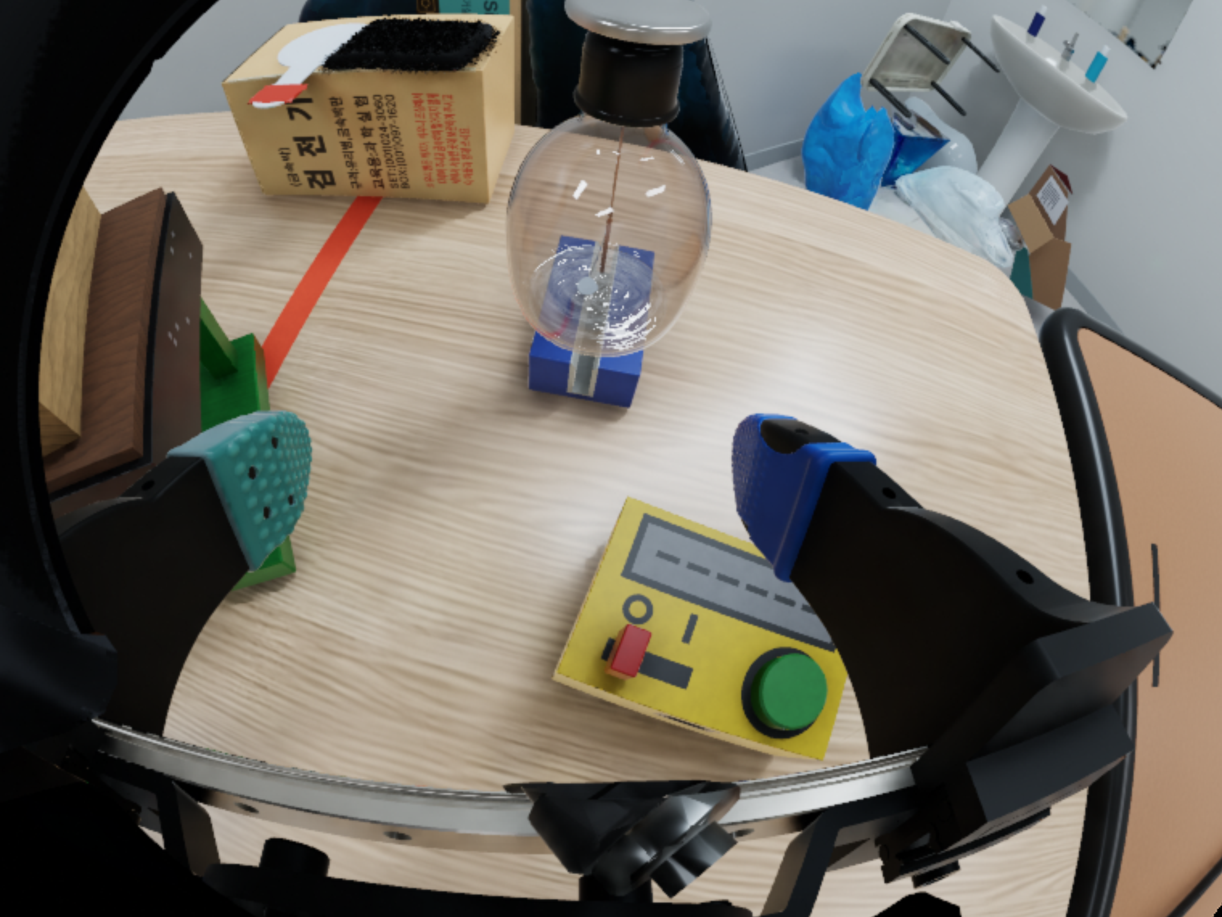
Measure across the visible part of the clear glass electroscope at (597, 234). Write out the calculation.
Real span ≈ 8.1 cm
Edge pixels: (506, 219), (707, 253)
Span in the image = √((707 - 506)² + (253 - 219)²) = 204 px
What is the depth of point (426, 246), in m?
0.331
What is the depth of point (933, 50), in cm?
79.8
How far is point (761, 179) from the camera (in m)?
0.378
